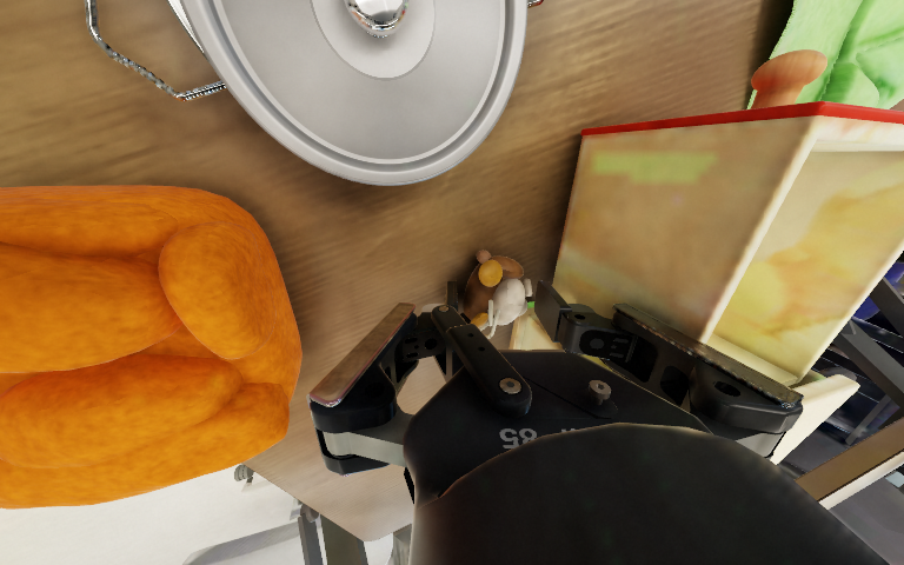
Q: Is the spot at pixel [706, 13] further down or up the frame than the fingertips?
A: Up
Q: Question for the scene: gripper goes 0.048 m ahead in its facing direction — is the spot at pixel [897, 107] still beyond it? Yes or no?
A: Yes
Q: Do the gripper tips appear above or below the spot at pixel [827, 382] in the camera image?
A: Above
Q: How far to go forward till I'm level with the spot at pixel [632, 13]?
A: 0.009 m
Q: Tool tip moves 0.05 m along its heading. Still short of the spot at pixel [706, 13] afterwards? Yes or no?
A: No
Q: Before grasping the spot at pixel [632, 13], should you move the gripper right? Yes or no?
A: Yes
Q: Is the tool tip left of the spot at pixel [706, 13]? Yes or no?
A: Yes
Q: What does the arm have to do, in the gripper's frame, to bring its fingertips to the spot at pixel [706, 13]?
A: 0.105 m right, then 0.150 m up, then 0.022 m forward
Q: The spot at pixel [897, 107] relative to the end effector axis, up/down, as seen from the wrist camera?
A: 0.122 m up
